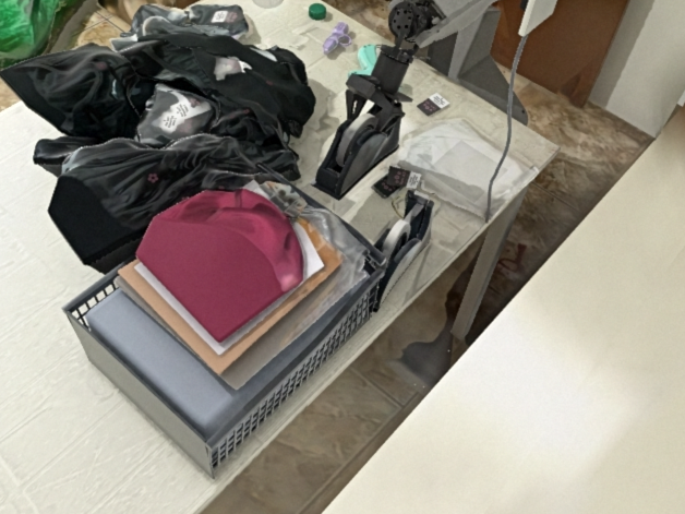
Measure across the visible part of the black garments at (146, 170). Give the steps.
Real size: about 40.9 cm
Endpoints: (50, 218), (251, 118)
Apparent size = sqrt((251 - 50)^2 + (218 - 118)^2) = 225 px
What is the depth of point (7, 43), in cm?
258.7
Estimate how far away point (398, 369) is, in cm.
207.9
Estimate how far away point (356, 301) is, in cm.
112.1
